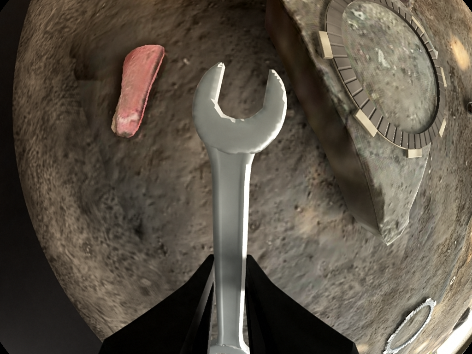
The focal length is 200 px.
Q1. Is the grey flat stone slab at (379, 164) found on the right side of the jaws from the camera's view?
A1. yep

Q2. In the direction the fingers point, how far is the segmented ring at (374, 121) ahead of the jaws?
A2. 0.7 cm

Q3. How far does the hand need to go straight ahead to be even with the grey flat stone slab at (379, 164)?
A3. 0.5 cm

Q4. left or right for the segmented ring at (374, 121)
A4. right

